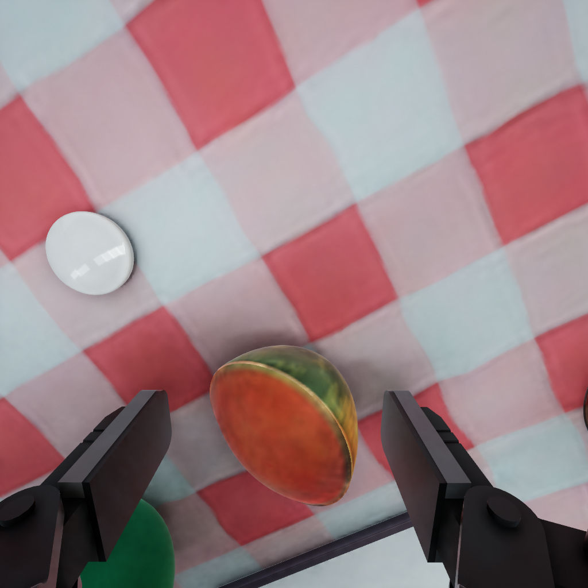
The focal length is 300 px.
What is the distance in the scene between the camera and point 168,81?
0.308ft

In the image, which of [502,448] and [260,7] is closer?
[260,7]

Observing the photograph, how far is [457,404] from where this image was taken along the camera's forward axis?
12.5cm

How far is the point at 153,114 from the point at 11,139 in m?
0.048

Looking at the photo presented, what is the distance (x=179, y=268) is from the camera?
0.358 feet

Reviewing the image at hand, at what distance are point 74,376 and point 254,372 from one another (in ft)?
0.284

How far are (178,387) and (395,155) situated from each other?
12.0 centimetres

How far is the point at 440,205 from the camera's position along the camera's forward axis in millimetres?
105

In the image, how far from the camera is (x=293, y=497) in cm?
9.1

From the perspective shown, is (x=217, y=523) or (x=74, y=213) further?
(x=217, y=523)

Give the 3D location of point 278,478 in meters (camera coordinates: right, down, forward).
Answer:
(-0.004, 0.052, 0.084)

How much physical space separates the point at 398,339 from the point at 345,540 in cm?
10.4

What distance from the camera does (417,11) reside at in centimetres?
9.0

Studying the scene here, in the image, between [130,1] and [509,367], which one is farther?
[509,367]

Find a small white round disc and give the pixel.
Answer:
[90,258]

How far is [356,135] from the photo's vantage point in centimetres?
9.9

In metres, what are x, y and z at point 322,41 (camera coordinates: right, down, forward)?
(0.009, -0.078, 0.092)

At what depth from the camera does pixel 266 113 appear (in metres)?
0.097
